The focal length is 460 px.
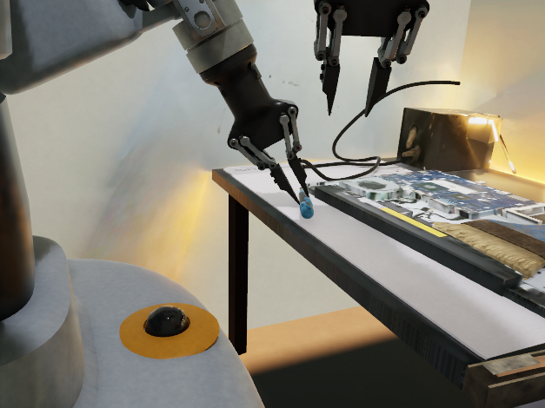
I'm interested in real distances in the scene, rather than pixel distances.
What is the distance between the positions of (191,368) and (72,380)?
0.097 metres

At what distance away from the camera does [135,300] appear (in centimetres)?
49.4

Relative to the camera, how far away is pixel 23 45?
456 millimetres

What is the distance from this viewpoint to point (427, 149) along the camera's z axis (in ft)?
2.641

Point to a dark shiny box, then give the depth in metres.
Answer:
(458,145), 0.802 metres

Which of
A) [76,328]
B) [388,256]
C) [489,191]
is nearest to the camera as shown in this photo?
[76,328]

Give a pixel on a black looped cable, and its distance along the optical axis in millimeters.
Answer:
[375,167], 774 millimeters

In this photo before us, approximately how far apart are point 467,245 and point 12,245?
0.388 meters

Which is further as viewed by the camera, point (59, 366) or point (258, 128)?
point (258, 128)

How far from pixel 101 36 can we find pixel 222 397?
1.182 feet

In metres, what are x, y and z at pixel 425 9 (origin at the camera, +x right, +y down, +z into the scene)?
(0.121, -0.153, 0.366)

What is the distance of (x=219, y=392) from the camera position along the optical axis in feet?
1.215

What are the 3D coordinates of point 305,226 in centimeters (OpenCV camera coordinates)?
(3.8, 2.5, 52.8)

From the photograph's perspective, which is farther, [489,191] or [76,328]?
[489,191]

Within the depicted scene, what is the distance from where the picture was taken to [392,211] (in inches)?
21.29

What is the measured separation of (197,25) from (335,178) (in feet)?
1.164

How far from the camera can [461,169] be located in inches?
32.44

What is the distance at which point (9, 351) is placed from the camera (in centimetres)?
28.6

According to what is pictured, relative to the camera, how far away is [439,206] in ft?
1.909
